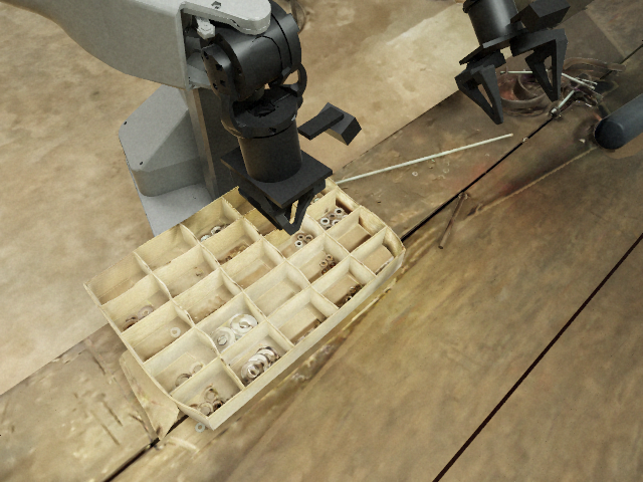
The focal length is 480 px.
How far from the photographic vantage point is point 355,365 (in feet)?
1.758

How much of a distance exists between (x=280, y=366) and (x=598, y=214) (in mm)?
494

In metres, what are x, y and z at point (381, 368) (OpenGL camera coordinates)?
(0.066, -0.141, -0.535)

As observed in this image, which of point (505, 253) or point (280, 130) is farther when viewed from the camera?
point (505, 253)

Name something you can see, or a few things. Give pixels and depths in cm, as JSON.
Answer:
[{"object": "long bolt", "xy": [461, 196], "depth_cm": 67.7}, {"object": "curved brown metal bands", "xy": [530, 100], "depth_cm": 75.9}, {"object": "beige parts tray", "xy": [162, 278], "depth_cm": 56.8}, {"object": "washer", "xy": [238, 320], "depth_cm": 55.3}]

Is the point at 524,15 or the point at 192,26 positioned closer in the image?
the point at 192,26

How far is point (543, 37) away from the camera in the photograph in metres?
0.625

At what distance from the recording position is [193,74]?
0.423 m

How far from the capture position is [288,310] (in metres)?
0.550

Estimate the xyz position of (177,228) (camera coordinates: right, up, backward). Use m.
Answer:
(-0.178, 0.015, -0.594)

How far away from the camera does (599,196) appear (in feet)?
2.292

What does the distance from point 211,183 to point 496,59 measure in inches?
33.09

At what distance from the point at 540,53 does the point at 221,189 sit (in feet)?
2.844

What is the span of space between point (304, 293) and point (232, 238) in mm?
131

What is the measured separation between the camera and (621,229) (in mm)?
664

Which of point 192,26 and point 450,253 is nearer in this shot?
point 192,26

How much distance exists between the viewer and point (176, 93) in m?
1.350

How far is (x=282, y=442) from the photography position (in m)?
0.486
